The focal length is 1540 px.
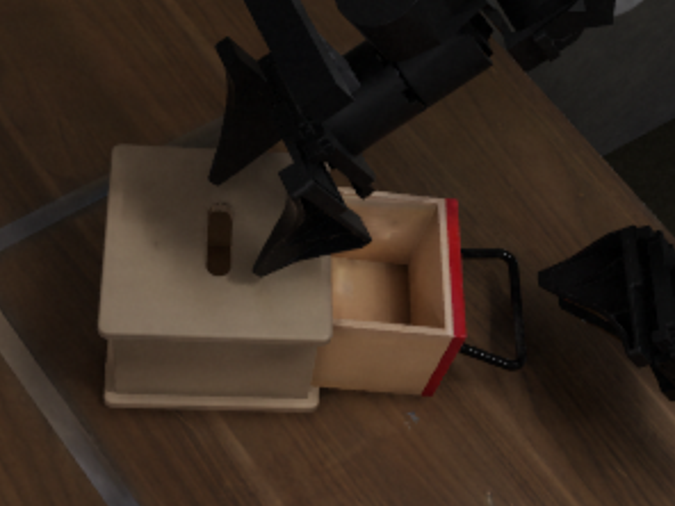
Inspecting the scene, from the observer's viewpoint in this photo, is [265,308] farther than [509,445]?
No

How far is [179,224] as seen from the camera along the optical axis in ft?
3.430

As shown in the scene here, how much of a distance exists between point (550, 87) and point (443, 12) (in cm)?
119.9

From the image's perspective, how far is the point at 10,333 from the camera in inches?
43.90

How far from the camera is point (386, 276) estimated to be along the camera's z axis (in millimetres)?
1162

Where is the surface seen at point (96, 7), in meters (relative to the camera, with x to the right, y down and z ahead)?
(-0.198, -0.202, 1.285)

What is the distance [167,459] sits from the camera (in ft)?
3.526

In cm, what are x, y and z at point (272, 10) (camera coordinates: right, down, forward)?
(-3.7, -13.9, 88.9)

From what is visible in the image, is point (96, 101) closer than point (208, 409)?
No

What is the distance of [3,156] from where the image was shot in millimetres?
1197

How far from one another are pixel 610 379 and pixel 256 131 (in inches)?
13.16

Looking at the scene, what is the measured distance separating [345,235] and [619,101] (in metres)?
1.316

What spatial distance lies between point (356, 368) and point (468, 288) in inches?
5.40

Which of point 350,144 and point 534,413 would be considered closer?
point 350,144

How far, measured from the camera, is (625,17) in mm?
2032

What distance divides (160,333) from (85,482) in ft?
0.435

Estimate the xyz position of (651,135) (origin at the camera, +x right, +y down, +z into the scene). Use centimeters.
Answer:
(49.6, -18.6, 242.2)

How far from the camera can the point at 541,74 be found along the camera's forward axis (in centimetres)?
201.3

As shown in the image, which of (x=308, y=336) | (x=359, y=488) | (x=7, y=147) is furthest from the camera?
(x=7, y=147)

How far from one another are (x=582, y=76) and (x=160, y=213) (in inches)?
45.54

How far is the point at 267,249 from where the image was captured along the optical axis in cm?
98.0

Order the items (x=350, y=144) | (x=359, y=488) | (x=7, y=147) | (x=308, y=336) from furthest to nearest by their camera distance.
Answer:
1. (x=7, y=147)
2. (x=359, y=488)
3. (x=308, y=336)
4. (x=350, y=144)

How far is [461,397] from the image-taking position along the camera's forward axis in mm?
1122
